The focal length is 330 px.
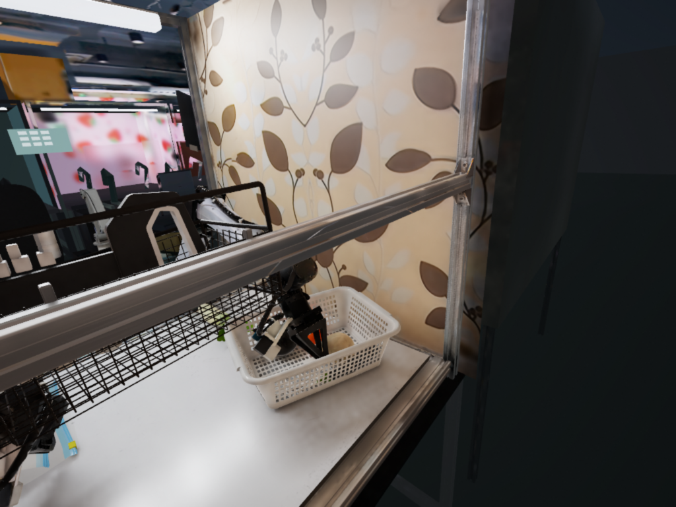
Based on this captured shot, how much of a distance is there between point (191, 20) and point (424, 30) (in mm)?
912

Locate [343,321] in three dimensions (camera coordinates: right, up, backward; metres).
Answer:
(0.015, -0.189, -0.906)

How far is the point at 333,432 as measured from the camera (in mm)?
593

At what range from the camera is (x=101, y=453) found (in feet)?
1.91

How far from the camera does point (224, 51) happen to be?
1062 mm

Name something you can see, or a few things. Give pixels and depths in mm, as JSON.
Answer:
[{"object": "white plastic basket", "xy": [245, 354], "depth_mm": 783}]

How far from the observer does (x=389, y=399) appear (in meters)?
0.66

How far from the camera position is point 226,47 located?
105.0cm

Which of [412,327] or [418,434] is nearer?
[418,434]

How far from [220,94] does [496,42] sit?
35.83 inches

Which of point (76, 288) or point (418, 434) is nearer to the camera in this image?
point (76, 288)

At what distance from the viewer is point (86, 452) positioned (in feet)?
1.92

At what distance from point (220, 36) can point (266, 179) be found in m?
0.47

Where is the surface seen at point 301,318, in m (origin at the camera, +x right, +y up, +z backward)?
(-0.073, -0.130, -0.655)

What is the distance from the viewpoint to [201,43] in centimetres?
113.1

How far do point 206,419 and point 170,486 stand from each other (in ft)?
0.42

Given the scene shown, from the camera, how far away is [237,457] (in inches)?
21.96

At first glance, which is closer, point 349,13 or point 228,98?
point 349,13
